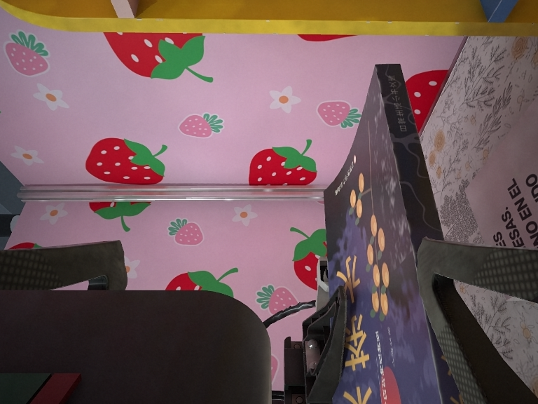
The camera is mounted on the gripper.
Moving forward 7.8 centimetres along where it's aimed, does the hand stay short of point (389, 306)? Write 1 for yes and 0 for no.
0

Gripper pointing at point (389, 306) with under 4.8 centimetres of offset from its axis? Write 1 for yes and 0 for no.
0

Fingertips to point (353, 304): how far? Report lengths in centimetres. A rough figure will do.
About 15 centimetres from point (353, 304).

How much do I need to move up or down, in my own frame, to center the gripper on point (319, 288)? Report lengths in centimetres. A rough figure will do.
Point (319, 288) is 13 centimetres down.

In the left-right direction, how far is point (319, 288) from the fingers? Report lengths in centimetres. A rough figure will do.
For point (319, 288): 4 centimetres right.

How much farther forward along the gripper's axis is point (319, 288) than the fingertips? Report lengths in centimetres. A rough figure will do.
I'd say 20 centimetres.

